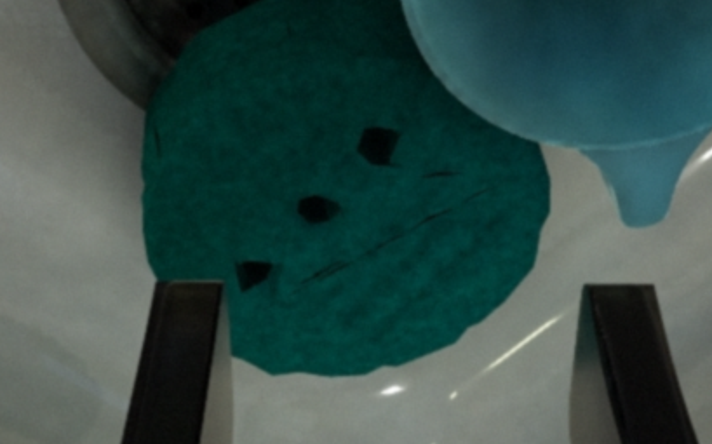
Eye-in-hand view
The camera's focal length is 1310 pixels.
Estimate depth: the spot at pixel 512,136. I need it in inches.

Looks like 12 inches.

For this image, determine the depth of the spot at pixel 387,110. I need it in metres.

0.29 metres from the camera.

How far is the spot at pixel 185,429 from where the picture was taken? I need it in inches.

The spot at pixel 185,429 sits about 5 inches away.

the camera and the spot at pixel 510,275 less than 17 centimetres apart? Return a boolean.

False

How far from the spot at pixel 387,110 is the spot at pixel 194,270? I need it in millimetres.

~61 millimetres

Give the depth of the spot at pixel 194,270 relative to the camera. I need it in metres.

Looks like 0.31 metres.

